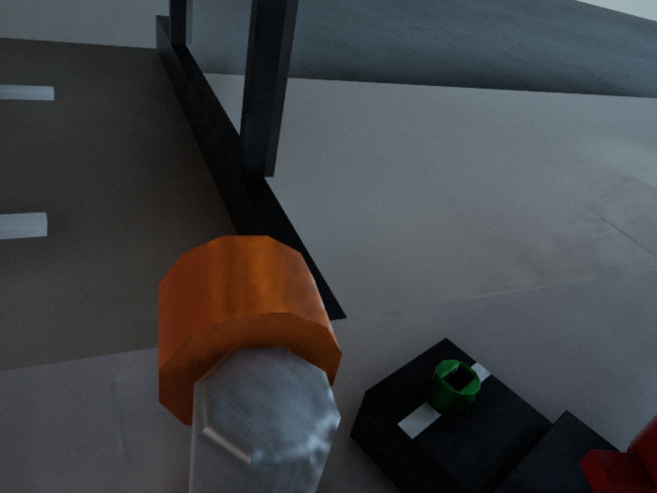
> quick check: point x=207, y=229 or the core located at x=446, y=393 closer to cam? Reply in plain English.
Looks like the core located at x=446, y=393.
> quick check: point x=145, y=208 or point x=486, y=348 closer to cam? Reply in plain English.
Looks like point x=486, y=348.
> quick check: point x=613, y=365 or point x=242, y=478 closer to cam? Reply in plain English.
Looks like point x=242, y=478.
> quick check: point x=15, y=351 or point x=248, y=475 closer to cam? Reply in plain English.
Looks like point x=248, y=475.
